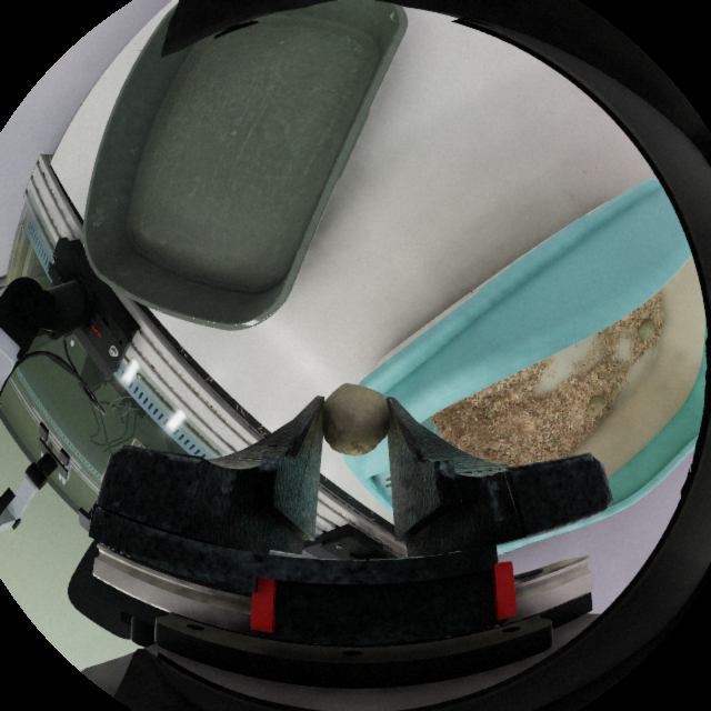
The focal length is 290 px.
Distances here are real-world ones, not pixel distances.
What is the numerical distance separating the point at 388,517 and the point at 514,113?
0.563m

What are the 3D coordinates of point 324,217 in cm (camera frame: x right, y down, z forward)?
(-2.9, -12.9, 24.8)

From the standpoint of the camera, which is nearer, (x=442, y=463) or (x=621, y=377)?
(x=442, y=463)

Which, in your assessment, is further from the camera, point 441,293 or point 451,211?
point 441,293

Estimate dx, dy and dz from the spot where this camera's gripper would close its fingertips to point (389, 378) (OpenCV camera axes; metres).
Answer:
(0.024, -0.002, 0.063)

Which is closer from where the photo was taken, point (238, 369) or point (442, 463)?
point (442, 463)

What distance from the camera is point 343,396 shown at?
13.2 cm

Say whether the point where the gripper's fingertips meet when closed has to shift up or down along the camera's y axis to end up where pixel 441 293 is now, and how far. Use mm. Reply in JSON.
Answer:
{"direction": "up", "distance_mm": 80}

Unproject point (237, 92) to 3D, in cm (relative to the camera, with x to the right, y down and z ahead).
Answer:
(-12.0, -26.6, 18.9)

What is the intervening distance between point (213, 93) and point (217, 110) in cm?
2.5

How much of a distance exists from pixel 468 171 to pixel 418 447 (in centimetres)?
26.1

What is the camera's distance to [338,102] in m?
0.197

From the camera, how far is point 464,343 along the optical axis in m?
0.181

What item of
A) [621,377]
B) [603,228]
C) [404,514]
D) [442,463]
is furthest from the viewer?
[621,377]

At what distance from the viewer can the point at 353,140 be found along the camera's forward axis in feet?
0.544

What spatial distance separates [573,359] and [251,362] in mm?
391

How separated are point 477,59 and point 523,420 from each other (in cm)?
43.0

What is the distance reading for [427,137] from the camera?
212mm

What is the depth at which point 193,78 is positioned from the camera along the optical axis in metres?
0.175

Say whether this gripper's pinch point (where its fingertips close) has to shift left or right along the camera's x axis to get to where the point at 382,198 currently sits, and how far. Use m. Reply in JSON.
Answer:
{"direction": "right", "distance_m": 0.025}

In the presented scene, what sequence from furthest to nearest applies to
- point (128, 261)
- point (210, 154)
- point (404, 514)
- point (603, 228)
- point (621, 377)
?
point (621, 377), point (128, 261), point (210, 154), point (603, 228), point (404, 514)

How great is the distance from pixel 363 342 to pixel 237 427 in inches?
7.92

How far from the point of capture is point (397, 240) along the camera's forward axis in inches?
10.02

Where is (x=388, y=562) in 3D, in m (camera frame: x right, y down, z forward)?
(0.004, 0.023, 0.026)

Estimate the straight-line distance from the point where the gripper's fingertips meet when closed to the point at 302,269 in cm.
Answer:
17.0

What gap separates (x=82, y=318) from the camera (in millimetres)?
241

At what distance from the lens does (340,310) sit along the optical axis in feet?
0.930
